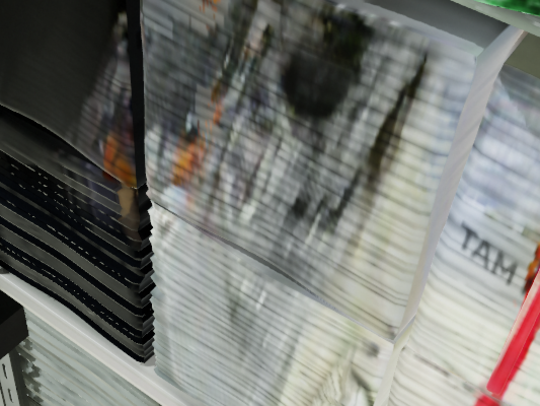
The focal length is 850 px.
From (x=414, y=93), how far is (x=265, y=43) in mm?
92

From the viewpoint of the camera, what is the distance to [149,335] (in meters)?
0.765

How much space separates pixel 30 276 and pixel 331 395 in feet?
1.171

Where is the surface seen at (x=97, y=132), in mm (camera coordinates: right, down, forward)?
(-124, -51, 611)

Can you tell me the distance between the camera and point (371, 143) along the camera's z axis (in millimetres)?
458

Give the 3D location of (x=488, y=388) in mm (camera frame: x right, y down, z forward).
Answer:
(133, 112, 515)

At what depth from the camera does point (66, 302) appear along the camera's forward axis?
817 mm

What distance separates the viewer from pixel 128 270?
0.706m

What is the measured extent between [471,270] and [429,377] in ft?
0.334

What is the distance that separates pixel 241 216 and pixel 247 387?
7.43 inches

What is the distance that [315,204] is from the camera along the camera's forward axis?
0.515 metres

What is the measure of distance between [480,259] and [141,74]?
25.2 cm

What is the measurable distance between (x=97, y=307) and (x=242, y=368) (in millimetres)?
167

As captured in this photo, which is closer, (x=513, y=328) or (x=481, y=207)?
(x=481, y=207)

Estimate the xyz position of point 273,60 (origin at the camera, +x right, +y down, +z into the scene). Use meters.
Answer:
(0.002, -0.079, 0.469)

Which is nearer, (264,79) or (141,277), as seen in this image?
(264,79)

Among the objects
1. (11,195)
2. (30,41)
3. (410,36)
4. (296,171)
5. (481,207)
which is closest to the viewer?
(410,36)

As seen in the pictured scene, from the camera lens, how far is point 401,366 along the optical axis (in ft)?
1.809

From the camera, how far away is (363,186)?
1.575 feet

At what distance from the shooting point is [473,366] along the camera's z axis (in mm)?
513

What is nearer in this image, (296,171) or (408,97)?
(408,97)

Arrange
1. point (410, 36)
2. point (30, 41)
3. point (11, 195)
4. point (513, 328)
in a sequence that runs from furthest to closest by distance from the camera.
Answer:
point (11, 195) > point (30, 41) > point (513, 328) > point (410, 36)

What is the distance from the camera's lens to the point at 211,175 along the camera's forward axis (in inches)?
22.03
